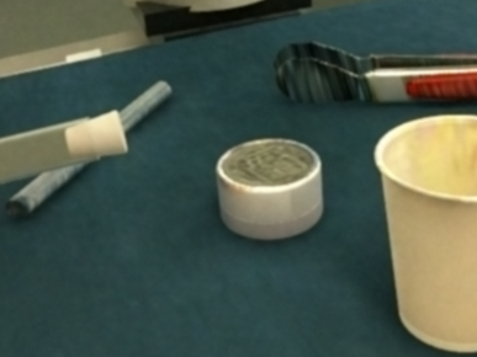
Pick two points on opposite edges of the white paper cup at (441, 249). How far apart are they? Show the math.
Physical size ≈ 10.6 cm
Opposite edges: (419, 338), (476, 117)
Size in the image = √((476 - 419)² + (338 - 117)²) = 228 px
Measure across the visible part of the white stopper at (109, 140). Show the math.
Physical size ≈ 1.9 cm
Opposite edges: (103, 115), (113, 155)
Size in the image = √((113 - 103)² + (155 - 115)²) = 41 px
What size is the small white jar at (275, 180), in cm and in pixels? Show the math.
Physical size ≈ 5.8 cm
Opposite edges: (218, 184), (320, 177)
Size in the image = √((320 - 218)² + (184 - 177)²) = 102 px
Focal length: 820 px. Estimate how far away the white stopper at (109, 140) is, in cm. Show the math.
Depth = focal length · physical size / size in the image = 820 · 1.9 / 41 = 38.0 cm
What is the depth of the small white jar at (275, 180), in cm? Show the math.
Depth = focal length · physical size / size in the image = 820 · 5.8 / 102 = 46.6 cm
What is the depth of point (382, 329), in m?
0.387
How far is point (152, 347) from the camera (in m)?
0.392
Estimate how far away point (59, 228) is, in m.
0.496
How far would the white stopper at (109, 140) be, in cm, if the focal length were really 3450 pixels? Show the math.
Depth = focal length · physical size / size in the image = 3450 · 1.9 / 41 = 159.9 cm
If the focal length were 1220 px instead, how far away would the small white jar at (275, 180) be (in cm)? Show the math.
Depth = focal length · physical size / size in the image = 1220 · 5.8 / 102 = 69.4 cm
